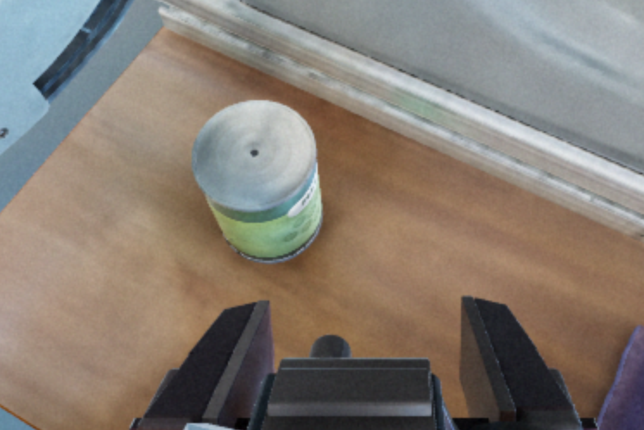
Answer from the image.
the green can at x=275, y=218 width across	4 centimetres
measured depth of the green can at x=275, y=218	23 centimetres
